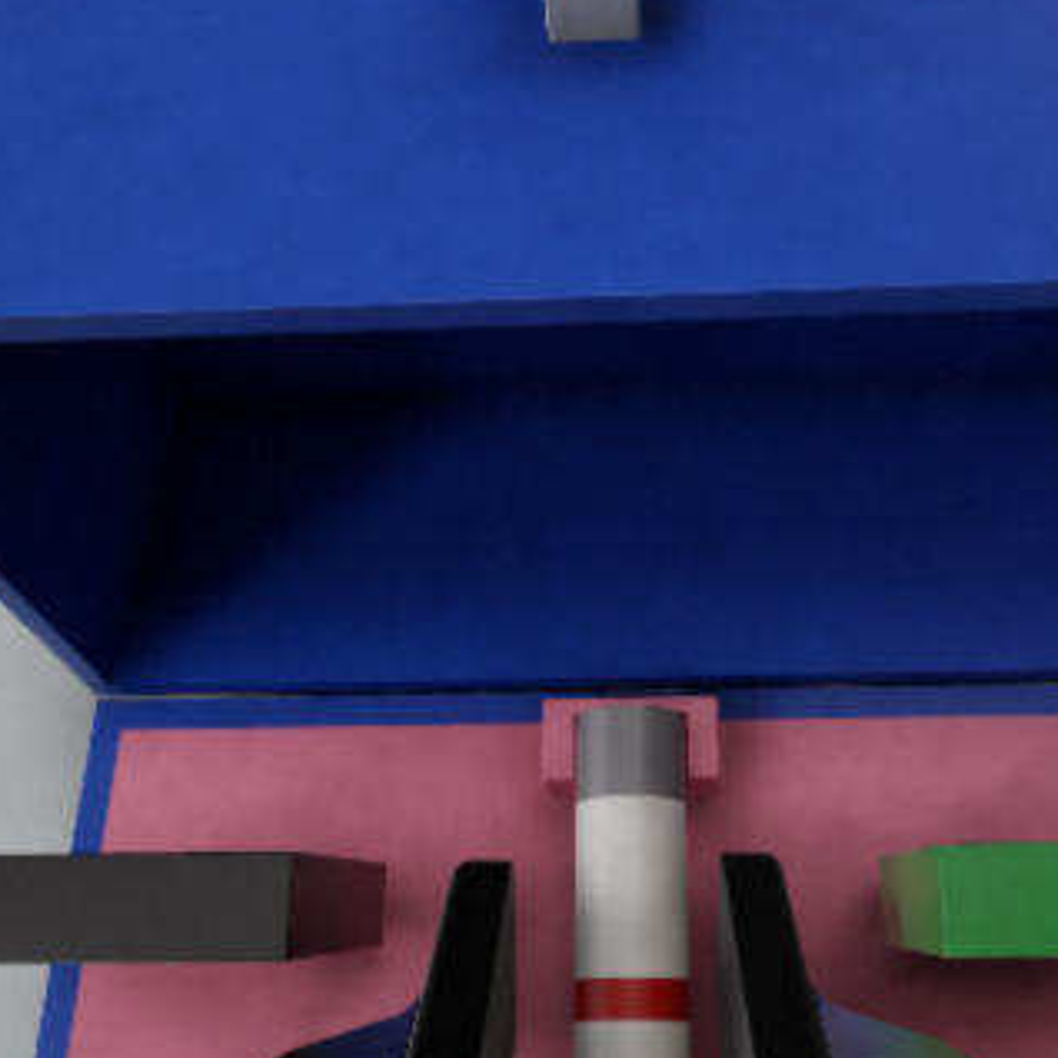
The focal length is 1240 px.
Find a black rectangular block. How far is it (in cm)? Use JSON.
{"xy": [34, 923], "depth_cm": 10.6}
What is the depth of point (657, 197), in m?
0.098
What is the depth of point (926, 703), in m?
0.150
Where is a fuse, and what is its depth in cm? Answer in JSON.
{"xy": [617, 1046], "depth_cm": 12.2}
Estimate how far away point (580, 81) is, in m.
0.106
